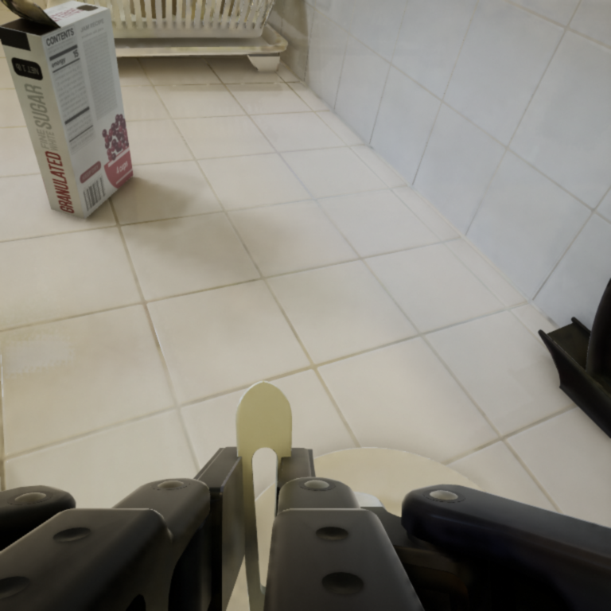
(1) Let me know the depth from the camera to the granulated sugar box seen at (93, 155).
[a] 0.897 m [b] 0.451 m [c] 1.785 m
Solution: b
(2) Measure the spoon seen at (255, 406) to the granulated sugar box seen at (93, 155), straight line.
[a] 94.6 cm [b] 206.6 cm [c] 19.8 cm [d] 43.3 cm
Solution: d
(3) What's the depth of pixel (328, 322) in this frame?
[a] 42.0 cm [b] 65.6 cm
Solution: a
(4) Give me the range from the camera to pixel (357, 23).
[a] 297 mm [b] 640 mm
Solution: b
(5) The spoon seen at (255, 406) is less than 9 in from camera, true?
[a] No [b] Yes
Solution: b
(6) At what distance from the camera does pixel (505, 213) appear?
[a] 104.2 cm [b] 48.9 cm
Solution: b
